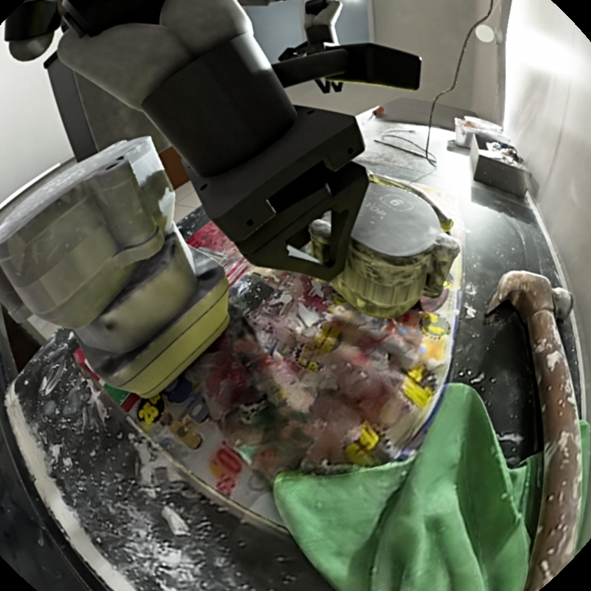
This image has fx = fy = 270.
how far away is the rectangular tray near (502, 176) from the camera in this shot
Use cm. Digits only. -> 32.9
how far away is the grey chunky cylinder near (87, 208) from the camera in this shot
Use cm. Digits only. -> 8.6
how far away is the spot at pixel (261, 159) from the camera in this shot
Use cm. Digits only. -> 9.2
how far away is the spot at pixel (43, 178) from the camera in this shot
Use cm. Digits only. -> 106.0
